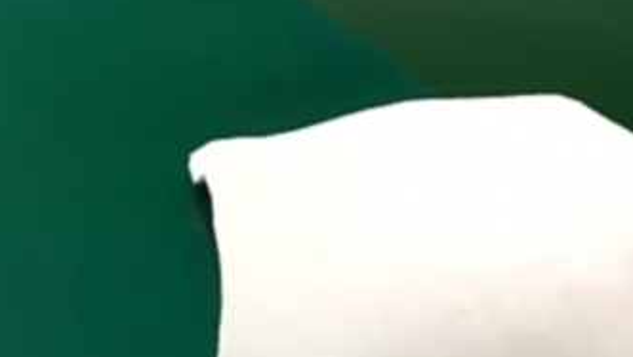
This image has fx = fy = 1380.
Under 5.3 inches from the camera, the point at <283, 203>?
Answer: No
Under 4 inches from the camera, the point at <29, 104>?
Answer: No
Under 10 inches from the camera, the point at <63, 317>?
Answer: Yes
